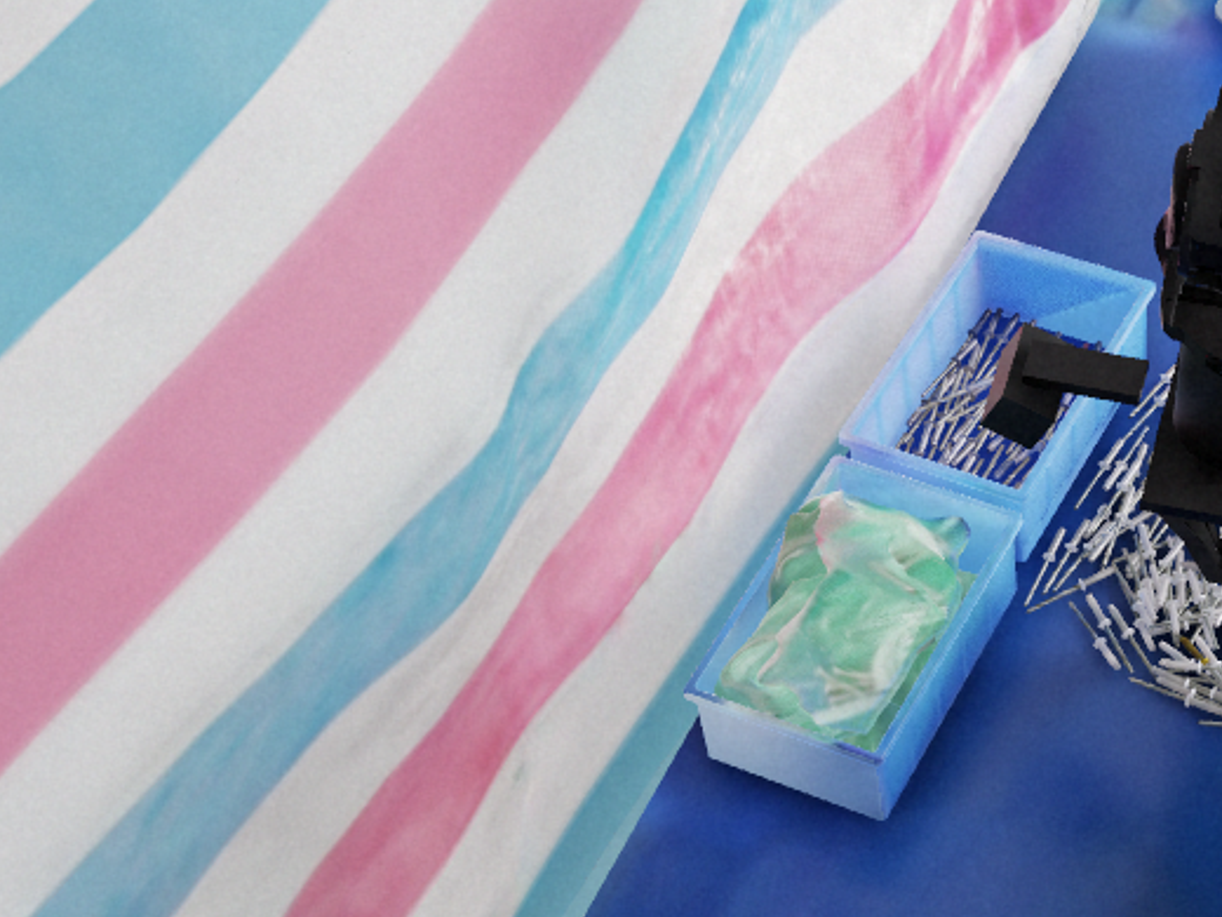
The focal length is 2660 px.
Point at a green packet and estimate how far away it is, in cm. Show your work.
Position in the image: (936, 591)
Edges: (778, 553), (963, 590)
Size in pixels = √((963 − 778)² + (590 − 553)²) = 189 px
Actual size ≈ 8.2 cm
Depth = focal length × actual size ÷ size in pixels = 2660 × 8.2 ÷ 189 = 115.4 cm
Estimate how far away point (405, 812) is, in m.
1.103
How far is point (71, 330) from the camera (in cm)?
79.7
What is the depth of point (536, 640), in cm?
116.2
